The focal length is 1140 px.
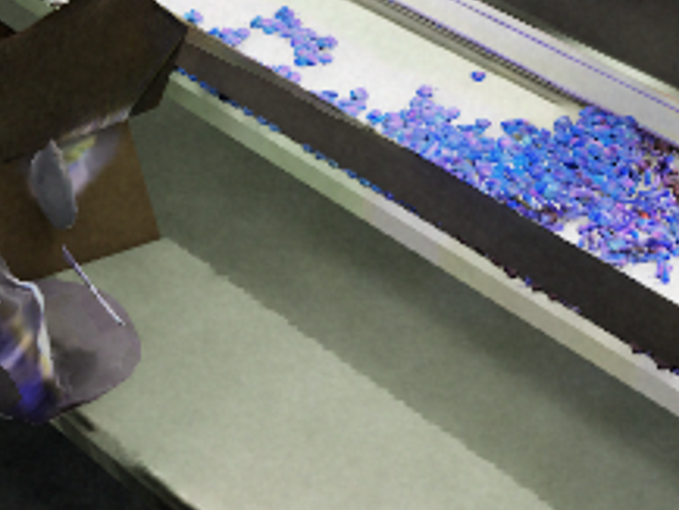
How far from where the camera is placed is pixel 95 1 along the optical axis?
0.784 meters

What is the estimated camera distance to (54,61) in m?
0.789

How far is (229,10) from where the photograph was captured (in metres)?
0.998

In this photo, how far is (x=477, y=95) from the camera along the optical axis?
34.94 inches

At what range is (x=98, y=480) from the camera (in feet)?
5.462

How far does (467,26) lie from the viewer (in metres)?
0.956

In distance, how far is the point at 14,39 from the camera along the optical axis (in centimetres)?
74.9

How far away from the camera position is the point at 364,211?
81.5 cm

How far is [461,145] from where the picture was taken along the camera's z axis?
833 mm
